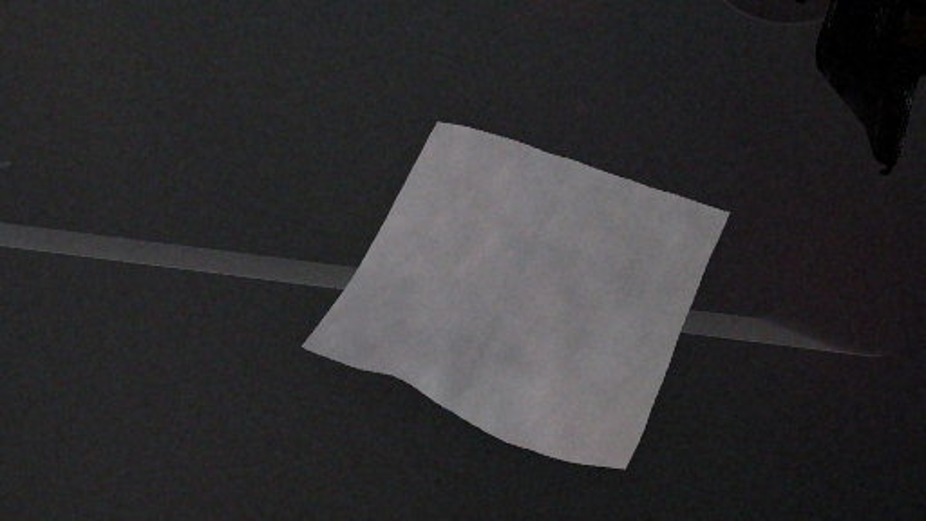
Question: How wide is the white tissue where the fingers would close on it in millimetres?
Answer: approx. 104 millimetres

